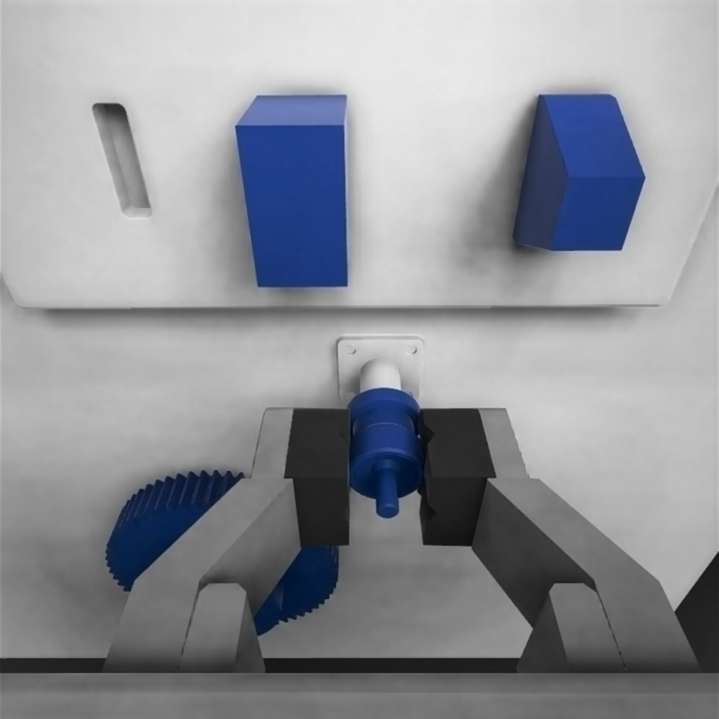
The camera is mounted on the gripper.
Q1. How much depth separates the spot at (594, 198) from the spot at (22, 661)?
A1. ~151 millimeters

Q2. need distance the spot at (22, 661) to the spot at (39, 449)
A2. ~146 millimeters

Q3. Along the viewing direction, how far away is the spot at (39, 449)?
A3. ~128 millimeters

